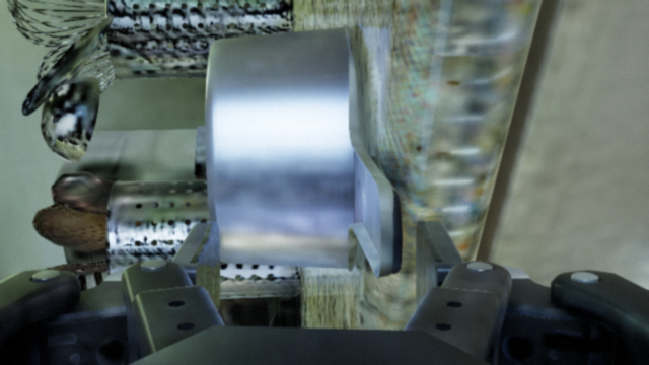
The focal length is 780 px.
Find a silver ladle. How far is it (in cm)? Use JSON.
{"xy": [70, 104], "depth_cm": 66.4}
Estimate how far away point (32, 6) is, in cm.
89.8
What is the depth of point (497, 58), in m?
0.183
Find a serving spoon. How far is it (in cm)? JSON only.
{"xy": [55, 77], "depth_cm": 66.4}
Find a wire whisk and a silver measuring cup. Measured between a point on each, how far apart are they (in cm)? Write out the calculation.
Wire whisk: pixel (45, 59), depth ≈ 79.9 cm
Silver measuring cup: pixel (295, 166), depth ≈ 23.5 cm
Gap across the image ≈ 30.4 cm
Depth gap = 79.9 - 23.5 = 56.4 cm
Straight-line distance = sqrt(gap across the image^2 + depth gap^2) = sqrt(30.4^2 + 56.4^2) = 64.1 cm
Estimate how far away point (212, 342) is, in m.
0.059
